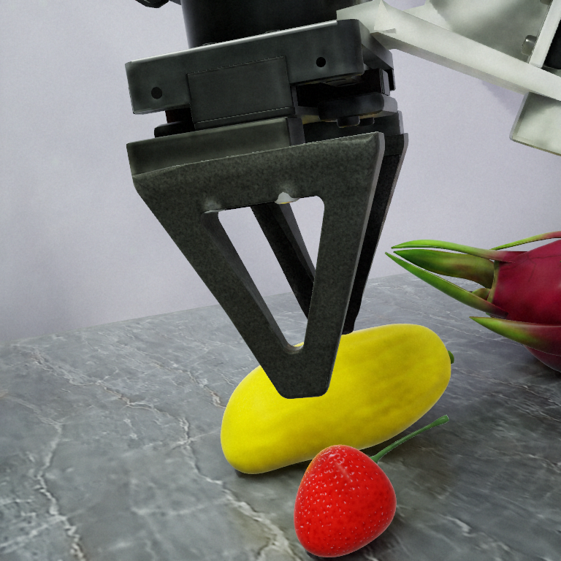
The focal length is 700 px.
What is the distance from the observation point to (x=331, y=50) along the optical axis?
0.174m

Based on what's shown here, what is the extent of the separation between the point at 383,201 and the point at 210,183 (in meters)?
0.093

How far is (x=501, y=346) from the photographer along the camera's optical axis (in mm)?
478

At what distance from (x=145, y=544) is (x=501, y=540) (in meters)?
0.141

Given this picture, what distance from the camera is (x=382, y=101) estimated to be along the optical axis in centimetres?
20.7

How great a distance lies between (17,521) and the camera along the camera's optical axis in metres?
0.308

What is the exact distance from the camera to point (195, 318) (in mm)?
604

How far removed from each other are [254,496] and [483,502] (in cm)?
9.9

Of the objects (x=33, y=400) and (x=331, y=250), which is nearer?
(x=331, y=250)

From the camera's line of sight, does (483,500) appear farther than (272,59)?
Yes

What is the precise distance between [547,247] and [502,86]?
218 mm

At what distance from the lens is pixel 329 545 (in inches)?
10.12

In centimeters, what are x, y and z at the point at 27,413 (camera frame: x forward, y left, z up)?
(42.5, 15.4, -8.1)

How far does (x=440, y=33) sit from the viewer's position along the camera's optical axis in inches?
7.63

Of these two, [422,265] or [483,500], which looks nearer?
[483,500]

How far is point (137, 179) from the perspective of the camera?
0.190 meters

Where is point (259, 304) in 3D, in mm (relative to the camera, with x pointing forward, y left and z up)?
(206, 6, -7)

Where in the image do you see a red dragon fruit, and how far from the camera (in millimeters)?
(512,306), 421 millimeters
